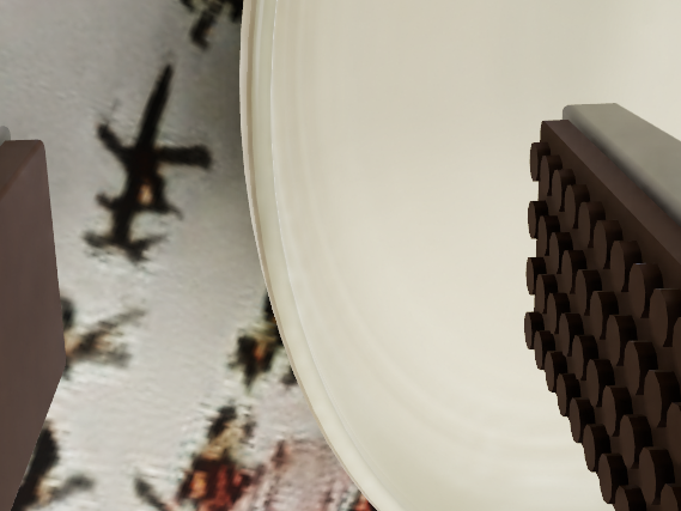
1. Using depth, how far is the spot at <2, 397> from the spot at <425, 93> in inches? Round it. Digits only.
5
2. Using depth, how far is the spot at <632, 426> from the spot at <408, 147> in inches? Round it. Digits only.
5
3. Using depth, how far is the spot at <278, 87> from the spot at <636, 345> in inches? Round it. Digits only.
4
